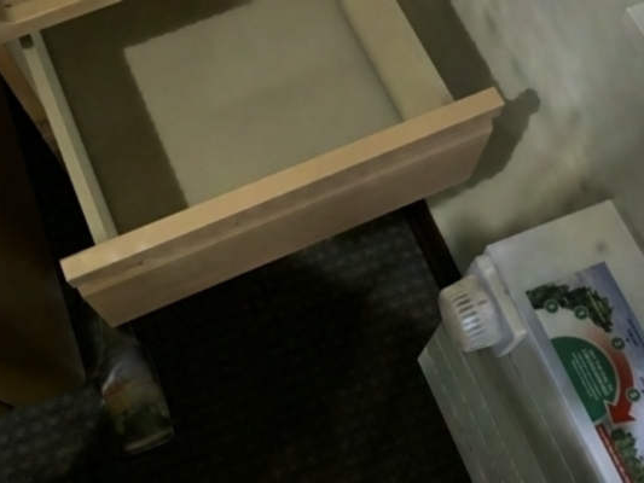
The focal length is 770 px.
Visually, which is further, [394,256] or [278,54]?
[394,256]

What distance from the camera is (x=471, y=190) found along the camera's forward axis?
102.4 cm

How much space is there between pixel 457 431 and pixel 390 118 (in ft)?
1.447

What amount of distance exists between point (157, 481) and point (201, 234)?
0.686 meters

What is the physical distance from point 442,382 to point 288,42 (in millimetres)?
464

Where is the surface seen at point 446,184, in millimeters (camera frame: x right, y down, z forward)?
(124, -57, 774)

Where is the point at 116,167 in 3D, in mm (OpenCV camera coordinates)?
(-205, -74, 769)

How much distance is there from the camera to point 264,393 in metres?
1.227

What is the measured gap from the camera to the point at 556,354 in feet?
2.093

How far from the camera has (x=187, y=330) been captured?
1.260 meters

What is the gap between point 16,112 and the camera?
139.3 centimetres

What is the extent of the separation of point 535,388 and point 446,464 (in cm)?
56.2

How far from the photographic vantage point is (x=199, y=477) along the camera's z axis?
3.873 feet

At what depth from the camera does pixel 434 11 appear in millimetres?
938

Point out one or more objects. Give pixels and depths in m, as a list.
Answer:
- thermostat knob (469, 319): 0.661 m
- bottle (132, 400): 1.163 m

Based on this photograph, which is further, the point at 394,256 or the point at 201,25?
the point at 394,256

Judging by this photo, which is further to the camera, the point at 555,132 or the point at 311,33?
the point at 311,33

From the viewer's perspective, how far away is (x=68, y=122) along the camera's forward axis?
71.0cm
